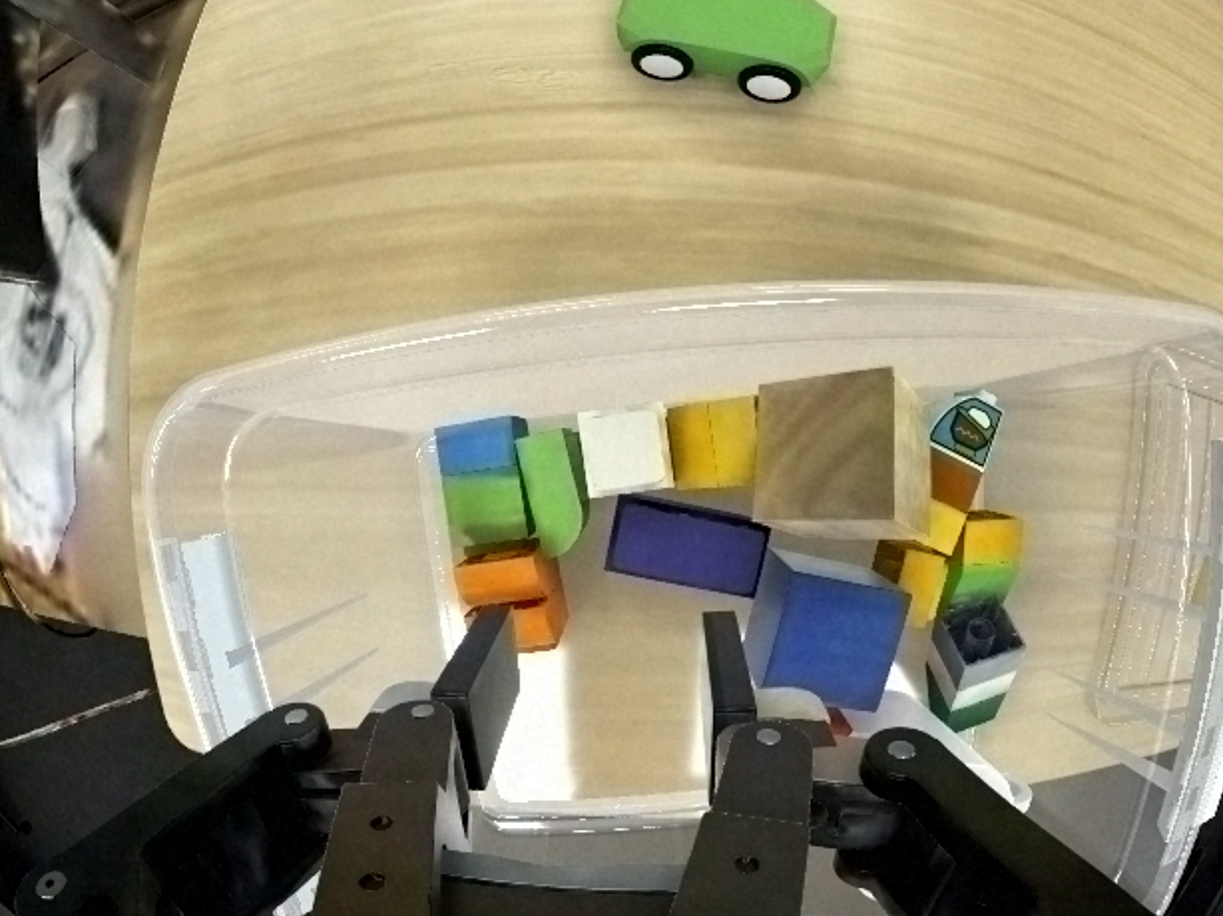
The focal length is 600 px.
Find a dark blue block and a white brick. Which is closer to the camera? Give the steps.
Dark blue block: at (735, 548), depth ≈ 23.8 cm
White brick: at (632, 453), depth ≈ 21.4 cm
Comparison: 21.4 < 23.8
Answer: white brick
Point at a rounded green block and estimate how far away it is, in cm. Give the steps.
Position in the image: (570, 514)
Edge pixels: (545, 432), (573, 545)
Size in the image = √((573 − 545)² + (545 − 432)²) = 116 px
Real size ≈ 4.5 cm
Depth = focal length × real size / size in the image = 600 × 4.5 / 116 = 23.3 cm
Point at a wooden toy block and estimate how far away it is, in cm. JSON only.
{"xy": [879, 480], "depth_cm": 17.5}
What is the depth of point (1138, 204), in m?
0.245
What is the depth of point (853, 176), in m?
0.245
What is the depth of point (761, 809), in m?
0.067
